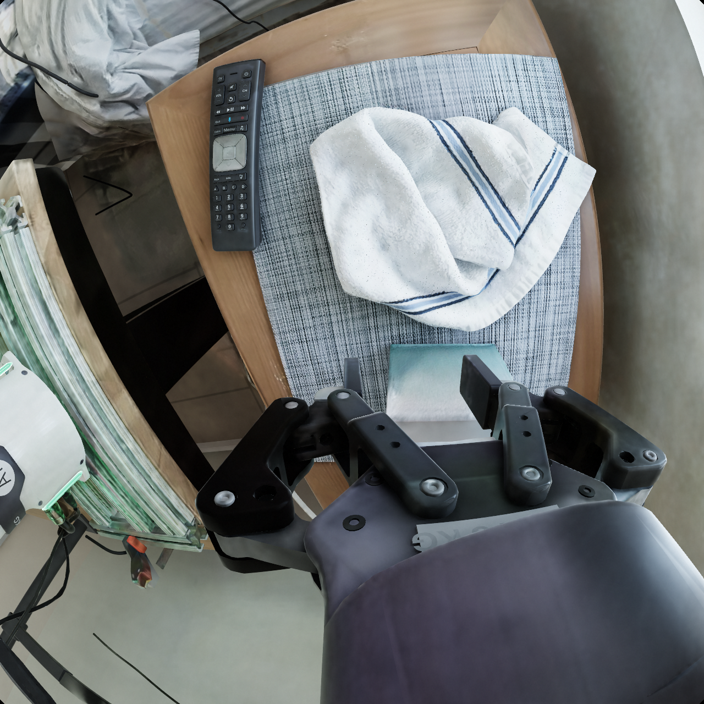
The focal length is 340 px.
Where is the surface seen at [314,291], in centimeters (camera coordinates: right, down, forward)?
(-3.7, -6.1, 33.8)

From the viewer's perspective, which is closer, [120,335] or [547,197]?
[547,197]

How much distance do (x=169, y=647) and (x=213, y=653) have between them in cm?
13.9

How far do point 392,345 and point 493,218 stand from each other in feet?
0.529

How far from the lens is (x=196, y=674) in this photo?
462 millimetres

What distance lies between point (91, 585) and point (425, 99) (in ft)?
4.773

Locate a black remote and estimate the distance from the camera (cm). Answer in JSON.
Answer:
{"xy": [240, 139], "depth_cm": 25.0}

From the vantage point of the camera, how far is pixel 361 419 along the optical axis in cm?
9.9

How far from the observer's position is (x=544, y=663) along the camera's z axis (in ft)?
0.064

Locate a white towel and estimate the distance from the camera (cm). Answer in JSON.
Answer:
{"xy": [422, 224], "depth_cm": 26.1}

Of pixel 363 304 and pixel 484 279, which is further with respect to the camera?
pixel 363 304

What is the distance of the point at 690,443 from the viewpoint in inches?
9.25

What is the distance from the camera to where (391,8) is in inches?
7.80

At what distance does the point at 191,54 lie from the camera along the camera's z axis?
0.364 meters

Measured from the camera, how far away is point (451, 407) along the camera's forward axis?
248 mm

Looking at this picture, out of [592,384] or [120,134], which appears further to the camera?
[120,134]

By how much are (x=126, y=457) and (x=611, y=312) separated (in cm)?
67.3

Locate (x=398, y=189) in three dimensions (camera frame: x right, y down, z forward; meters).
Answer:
(0.037, -0.131, 0.251)

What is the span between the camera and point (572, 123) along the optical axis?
225mm
